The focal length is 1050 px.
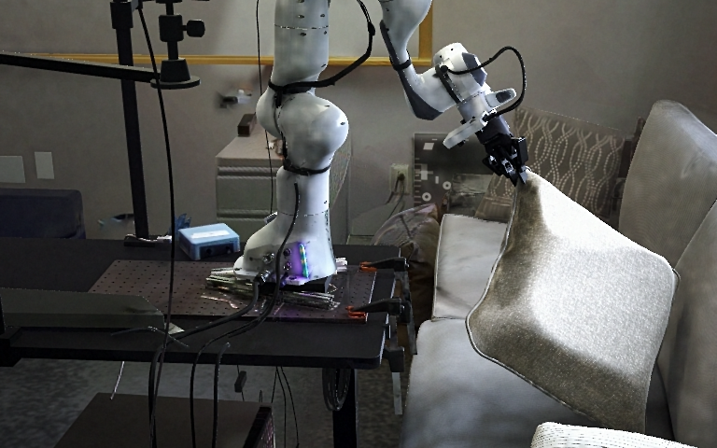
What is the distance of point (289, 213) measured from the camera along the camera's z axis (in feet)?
7.23

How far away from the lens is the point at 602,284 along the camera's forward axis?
2.34 meters

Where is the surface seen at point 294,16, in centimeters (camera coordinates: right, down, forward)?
(-12.5, -40.7, 206.8)

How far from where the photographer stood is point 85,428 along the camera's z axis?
257.6 cm

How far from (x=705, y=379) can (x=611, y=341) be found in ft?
0.69

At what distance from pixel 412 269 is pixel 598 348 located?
1336 millimetres

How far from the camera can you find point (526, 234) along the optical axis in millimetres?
2329

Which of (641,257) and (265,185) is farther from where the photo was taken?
(265,185)

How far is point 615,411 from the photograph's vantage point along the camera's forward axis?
227.2 cm

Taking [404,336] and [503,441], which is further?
[404,336]

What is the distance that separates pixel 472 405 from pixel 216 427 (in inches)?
26.97

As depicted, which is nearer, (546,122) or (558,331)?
(558,331)

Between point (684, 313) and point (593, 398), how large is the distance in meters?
0.44

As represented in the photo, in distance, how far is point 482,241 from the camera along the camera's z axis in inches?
139.20

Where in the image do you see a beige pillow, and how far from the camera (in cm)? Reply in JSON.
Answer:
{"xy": [618, 299], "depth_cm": 234.5}

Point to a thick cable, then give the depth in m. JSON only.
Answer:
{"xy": [252, 303], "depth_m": 2.134}

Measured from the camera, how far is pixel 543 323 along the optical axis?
2196 mm

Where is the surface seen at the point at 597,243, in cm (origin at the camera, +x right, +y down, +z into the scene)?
(53.6, 4.3, 237.0)

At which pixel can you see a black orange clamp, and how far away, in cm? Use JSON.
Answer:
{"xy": [395, 261], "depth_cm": 237.5}

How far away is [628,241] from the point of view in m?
2.43
